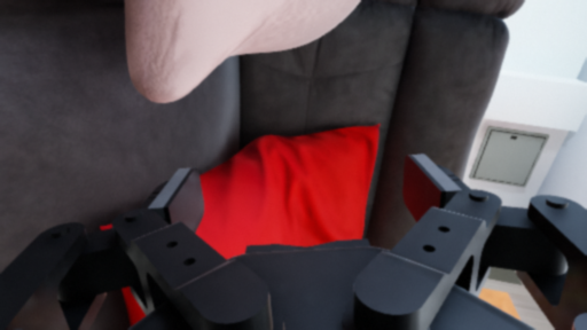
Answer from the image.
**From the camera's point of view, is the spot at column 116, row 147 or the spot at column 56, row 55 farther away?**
the spot at column 116, row 147

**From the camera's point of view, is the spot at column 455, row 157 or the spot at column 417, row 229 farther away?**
the spot at column 455, row 157

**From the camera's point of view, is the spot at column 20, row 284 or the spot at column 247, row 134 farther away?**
the spot at column 247, row 134

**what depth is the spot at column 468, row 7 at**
65.0 cm

